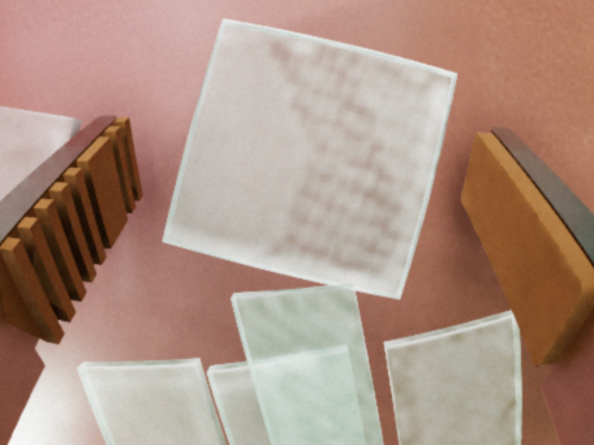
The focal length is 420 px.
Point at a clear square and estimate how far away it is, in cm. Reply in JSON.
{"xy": [332, 210], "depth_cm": 8.2}
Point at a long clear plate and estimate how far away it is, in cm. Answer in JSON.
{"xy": [437, 405], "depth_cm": 8.1}
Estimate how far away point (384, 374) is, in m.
0.086
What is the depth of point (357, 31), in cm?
8.6
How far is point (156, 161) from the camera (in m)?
0.088
